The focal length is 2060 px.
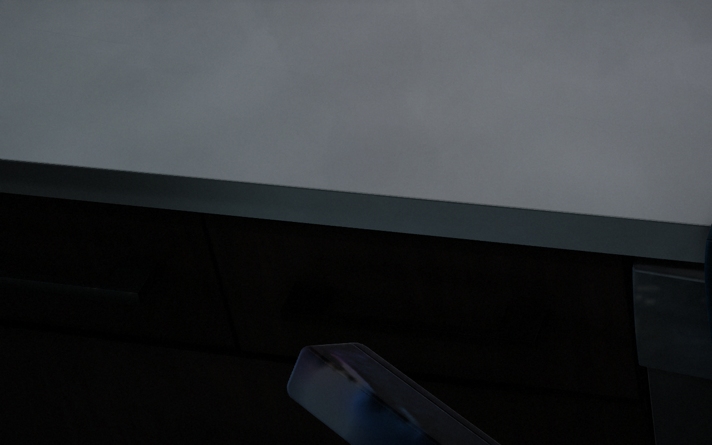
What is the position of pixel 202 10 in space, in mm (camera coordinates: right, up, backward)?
(-140, 193, -1878)

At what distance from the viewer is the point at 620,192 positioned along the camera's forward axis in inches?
61.82

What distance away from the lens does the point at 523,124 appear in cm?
165.8

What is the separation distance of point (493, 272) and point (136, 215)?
31.9 cm

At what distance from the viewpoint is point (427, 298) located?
1.692 m

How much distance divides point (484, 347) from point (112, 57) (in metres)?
0.433

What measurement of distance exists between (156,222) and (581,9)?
1.336 ft

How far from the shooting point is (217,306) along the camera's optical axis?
1.792m

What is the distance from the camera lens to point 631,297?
161.9cm

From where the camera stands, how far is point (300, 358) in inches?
40.06

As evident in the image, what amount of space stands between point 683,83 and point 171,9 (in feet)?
1.628

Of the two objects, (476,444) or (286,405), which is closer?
(476,444)

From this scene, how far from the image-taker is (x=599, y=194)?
157.3 cm

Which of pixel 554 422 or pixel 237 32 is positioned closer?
pixel 554 422

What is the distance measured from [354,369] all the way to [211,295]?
0.790 metres

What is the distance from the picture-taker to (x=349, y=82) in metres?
1.748

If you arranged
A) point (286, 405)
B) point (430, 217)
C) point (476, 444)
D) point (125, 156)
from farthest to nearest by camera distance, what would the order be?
point (286, 405) → point (125, 156) → point (430, 217) → point (476, 444)

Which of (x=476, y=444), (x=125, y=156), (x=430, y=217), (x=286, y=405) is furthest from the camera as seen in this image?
(x=286, y=405)

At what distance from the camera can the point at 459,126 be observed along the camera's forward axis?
1672mm

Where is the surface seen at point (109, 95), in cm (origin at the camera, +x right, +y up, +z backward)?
(-21.5, 11.0, -179.5)

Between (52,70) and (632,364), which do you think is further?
(52,70)

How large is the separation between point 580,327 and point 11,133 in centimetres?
51.8

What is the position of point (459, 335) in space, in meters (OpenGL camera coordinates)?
(0.082, -0.090, -1.649)
